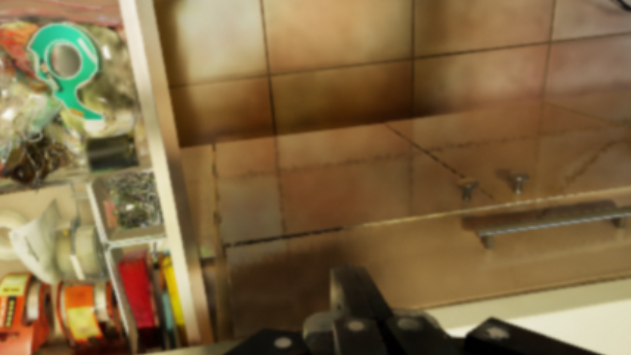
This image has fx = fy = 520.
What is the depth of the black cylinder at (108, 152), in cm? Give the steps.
Physical span ~ 5.5 cm
Endpoints: (84, 158), (138, 147)
Apparent span = sqrt((138 - 84)**2 + (158 - 147)**2) = 55 px
Distance = focal length * physical span / apparent span = 520 * 5.5 / 55 = 52.0 cm
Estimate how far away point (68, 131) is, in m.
0.524
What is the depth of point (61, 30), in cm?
45.0
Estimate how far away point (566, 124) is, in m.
1.061
